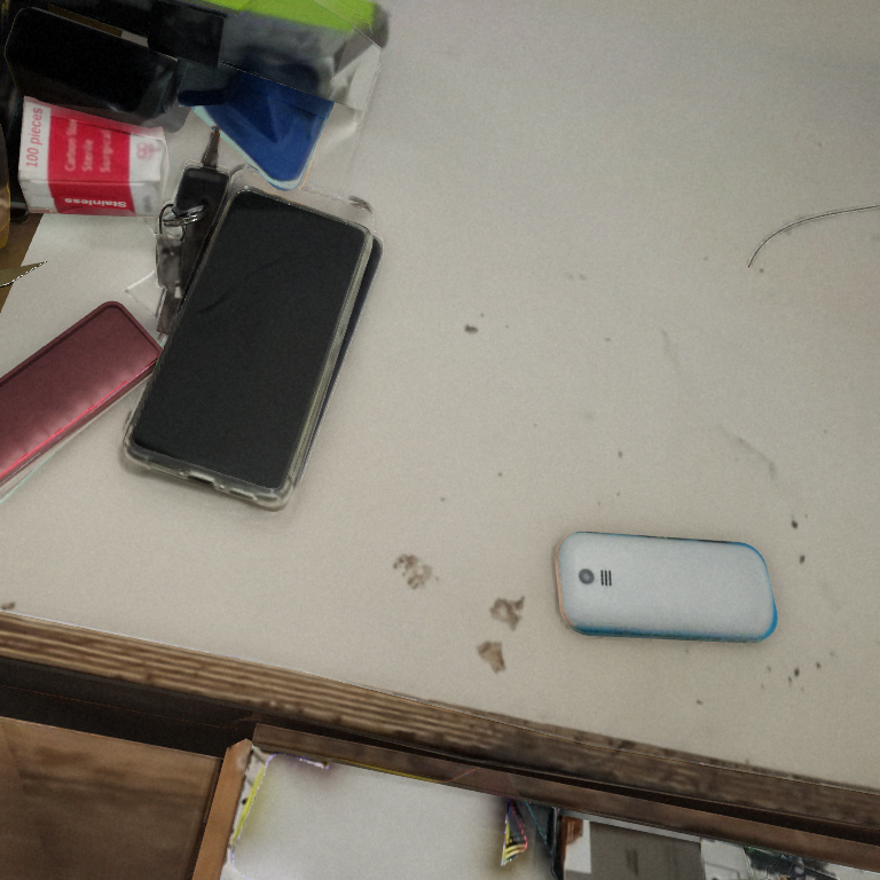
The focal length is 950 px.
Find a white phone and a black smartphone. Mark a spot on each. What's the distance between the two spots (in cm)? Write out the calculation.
White phone: at (697, 606), depth ≈ 50.2 cm
Black smartphone: at (262, 315), depth ≈ 52.8 cm
Difference across the image ≈ 28.3 cm
Depth difference = 52.8 - 50.2 = 2.6 cm
Total distance = √(difference across the image² + depth difference²) = √(28.3² + 2.6²) = 28.4 cm
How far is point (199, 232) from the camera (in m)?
0.566
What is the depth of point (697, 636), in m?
0.498
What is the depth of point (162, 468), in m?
0.482
